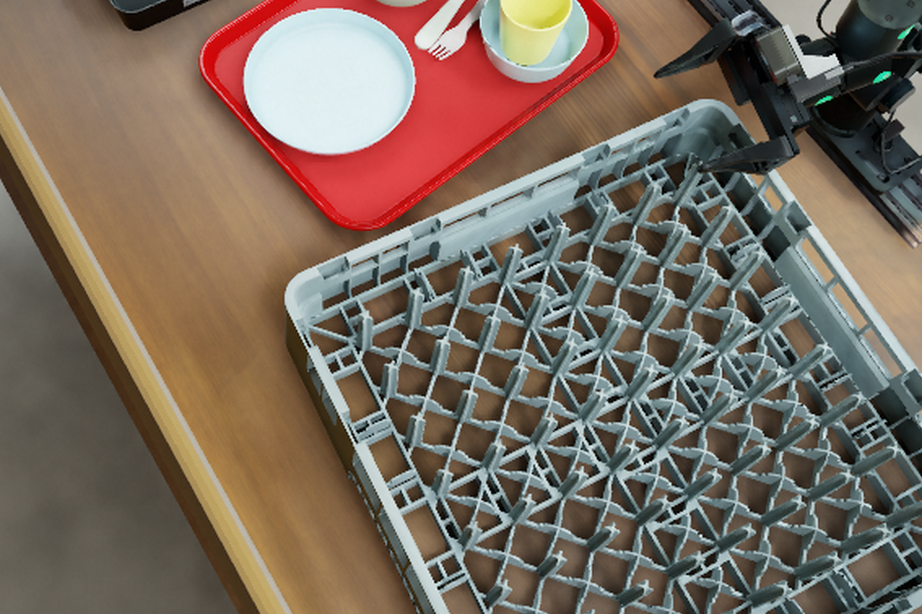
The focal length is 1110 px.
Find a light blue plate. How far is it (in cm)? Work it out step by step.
Location: (339, 98)
Edge pixels: (243, 81), (414, 81)
Apparent size = 414 - 243 = 171 px
Real size ≈ 18.6 cm
Depth = focal length * real size / apparent size = 1110 * 18.6 / 171 = 120.7 cm
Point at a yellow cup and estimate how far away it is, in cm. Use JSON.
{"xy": [548, 7], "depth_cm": 123.0}
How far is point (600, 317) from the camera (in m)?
1.125
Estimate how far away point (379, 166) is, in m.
1.183
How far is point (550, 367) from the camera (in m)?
1.075
